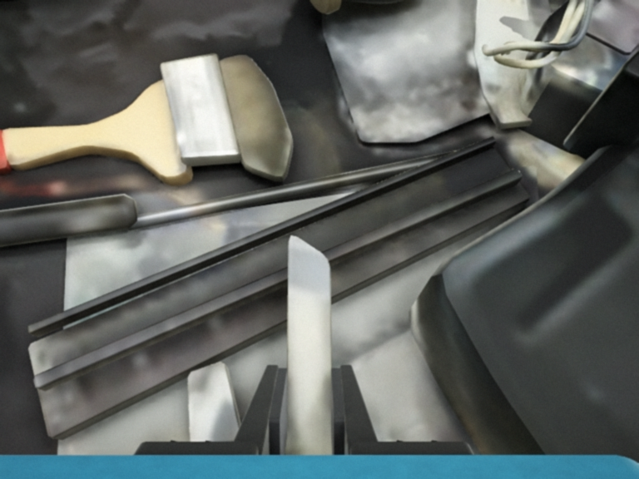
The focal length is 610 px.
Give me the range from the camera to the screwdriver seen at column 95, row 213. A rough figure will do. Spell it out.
twenty-nine centimetres

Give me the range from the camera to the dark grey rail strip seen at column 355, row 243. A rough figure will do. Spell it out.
twenty-eight centimetres

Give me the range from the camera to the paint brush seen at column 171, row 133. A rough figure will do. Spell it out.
thirty-one centimetres

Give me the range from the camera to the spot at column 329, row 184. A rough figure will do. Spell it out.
thirty-one centimetres

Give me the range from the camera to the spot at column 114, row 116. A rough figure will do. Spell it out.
thirty-two centimetres

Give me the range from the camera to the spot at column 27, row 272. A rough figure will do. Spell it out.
thirty centimetres

